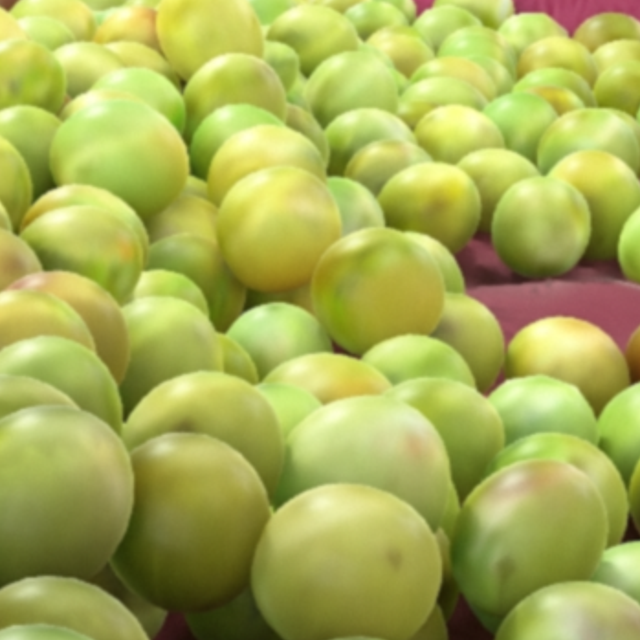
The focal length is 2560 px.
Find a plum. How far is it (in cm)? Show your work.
Position in the image: (534, 224)
Edge pixels: (540, 176), (540, 278)
Apparent size = 278 - 176 = 102 px
Actual size ~ 3.2 cm
Depth = focal length * actual size / apparent size = 2560 * 3.2 / 102 = 80.3 cm
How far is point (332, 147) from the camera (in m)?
0.88
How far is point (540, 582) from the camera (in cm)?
51.2
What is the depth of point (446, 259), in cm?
73.2
